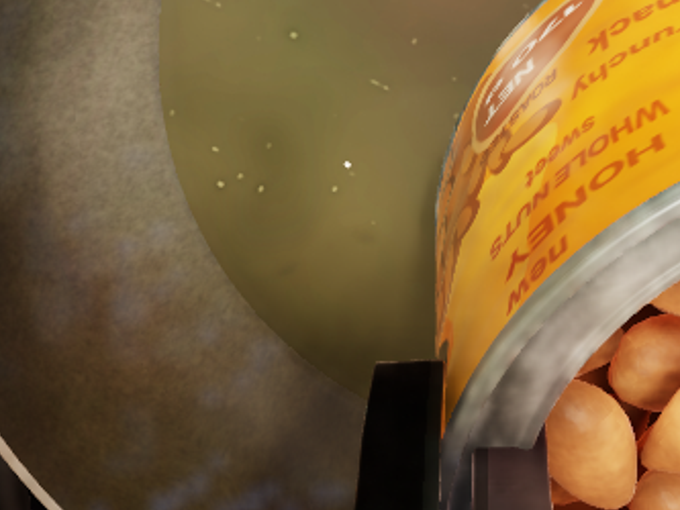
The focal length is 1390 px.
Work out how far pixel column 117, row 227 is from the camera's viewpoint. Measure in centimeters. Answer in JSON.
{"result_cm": 22.9}
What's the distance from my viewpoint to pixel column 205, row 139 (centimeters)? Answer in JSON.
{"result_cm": 23.0}
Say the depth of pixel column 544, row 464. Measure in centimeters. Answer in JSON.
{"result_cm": 11.9}
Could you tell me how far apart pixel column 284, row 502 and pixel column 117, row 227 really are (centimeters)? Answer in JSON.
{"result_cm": 5.6}
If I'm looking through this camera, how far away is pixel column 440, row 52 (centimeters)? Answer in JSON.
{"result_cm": 22.0}
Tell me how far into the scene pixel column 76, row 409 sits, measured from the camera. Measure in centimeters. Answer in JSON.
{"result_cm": 22.4}
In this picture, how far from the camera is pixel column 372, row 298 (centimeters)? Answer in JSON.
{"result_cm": 24.2}
